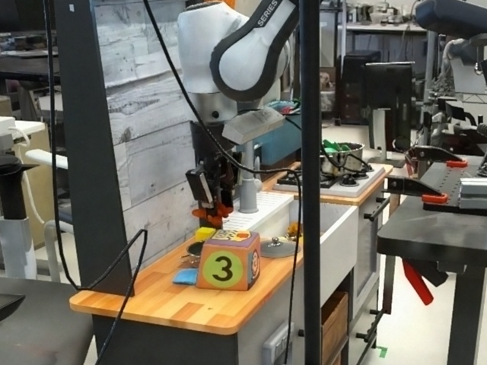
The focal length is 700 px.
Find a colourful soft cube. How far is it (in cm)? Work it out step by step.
Location: (234, 259)
Edge pixels: (215, 289), (219, 229)
Span in the image = sqrt((219 - 215)^2 + (289 - 229)^2) = 60 px
True span ≈ 10.7 cm
Depth = focal length * true span / span in the image = 700 * 10.7 / 60 = 124.8 cm
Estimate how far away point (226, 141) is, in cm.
117.5
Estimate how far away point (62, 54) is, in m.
1.01
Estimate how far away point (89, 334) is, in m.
1.25
